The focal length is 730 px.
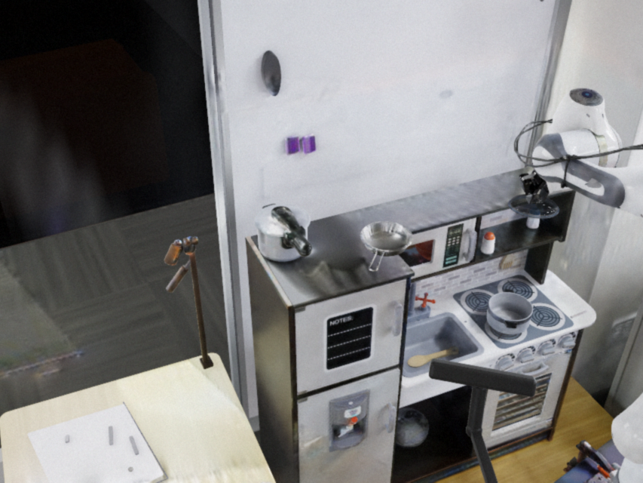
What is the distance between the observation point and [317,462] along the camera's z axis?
1.961m

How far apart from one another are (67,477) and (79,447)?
95 millimetres

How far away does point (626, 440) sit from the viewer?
1.360m

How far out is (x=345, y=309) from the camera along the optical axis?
5.515 feet

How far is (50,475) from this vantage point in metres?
1.876

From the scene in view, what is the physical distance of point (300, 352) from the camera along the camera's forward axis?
1700mm

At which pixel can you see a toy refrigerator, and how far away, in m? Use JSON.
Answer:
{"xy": [368, 331], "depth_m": 1.753}

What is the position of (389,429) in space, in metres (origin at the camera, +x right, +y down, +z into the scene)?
(0.180, 0.496, 1.945)

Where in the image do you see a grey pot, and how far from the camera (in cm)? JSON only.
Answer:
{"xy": [500, 315], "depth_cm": 213.3}

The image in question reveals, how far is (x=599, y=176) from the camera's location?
1.386 m

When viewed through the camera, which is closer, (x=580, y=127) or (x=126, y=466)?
(x=580, y=127)

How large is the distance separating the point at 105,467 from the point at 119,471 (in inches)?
1.56

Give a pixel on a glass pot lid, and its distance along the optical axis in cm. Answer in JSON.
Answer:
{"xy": [535, 211], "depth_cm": 179.1}

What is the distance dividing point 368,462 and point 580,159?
1050 millimetres

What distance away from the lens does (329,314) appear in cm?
166.8

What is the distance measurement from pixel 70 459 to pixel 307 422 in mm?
639

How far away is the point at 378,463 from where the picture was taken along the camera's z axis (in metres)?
2.068

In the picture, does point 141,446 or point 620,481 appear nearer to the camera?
point 620,481

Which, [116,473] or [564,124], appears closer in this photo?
[564,124]

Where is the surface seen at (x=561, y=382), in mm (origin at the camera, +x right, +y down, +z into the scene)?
(737, 431, 2259)
